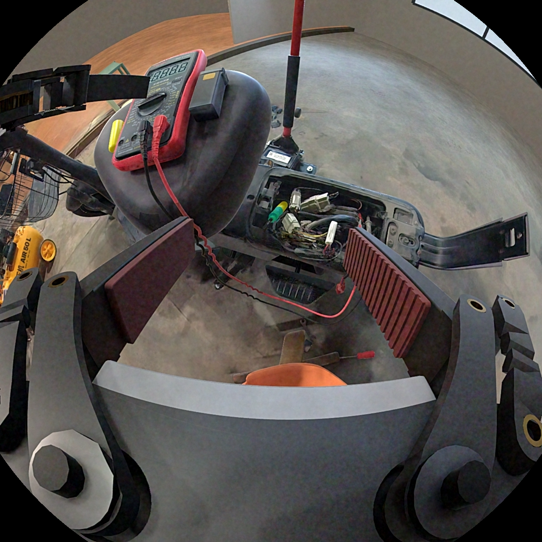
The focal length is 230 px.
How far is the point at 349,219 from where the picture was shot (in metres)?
0.369

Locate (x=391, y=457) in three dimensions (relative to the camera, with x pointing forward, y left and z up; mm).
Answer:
(17, -14, -22)

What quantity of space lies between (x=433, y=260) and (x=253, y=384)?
393 mm

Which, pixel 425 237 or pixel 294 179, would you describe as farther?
pixel 294 179

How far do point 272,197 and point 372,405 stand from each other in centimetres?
41.7

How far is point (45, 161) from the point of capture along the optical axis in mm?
374

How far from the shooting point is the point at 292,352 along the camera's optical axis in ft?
1.449

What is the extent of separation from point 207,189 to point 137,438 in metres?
0.208

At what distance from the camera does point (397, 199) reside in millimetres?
356

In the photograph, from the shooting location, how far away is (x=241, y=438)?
2.0 cm

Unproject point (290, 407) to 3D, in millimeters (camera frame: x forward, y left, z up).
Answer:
(25, -2, -17)

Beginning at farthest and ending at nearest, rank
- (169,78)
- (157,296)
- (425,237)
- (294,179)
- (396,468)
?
1. (294,179)
2. (425,237)
3. (169,78)
4. (157,296)
5. (396,468)

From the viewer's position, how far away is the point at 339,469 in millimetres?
17

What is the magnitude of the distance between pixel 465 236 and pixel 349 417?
15.65 inches

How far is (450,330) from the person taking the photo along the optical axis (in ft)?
0.133

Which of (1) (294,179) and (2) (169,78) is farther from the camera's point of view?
(1) (294,179)

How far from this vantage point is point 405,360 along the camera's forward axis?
0.188ft
